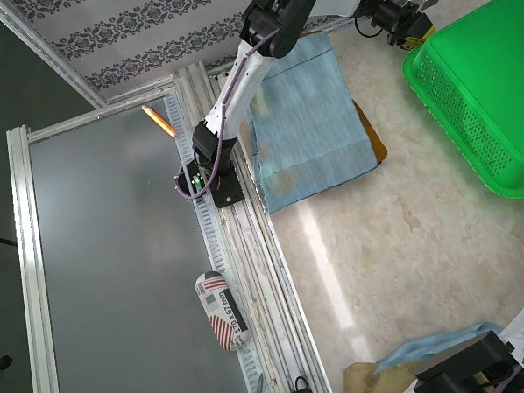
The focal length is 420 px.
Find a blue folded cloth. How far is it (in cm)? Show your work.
Pixel: (299, 136)
Endpoints: (249, 140), (352, 98)
Apparent size = √((352 - 249)² + (140 - 98)²) = 111 px
Real size ≈ 23.7 cm
Depth = focal length × real size / apparent size = 420 × 23.7 / 111 = 89.7 cm
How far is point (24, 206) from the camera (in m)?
1.075
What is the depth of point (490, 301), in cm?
79.6
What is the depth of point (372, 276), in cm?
85.3
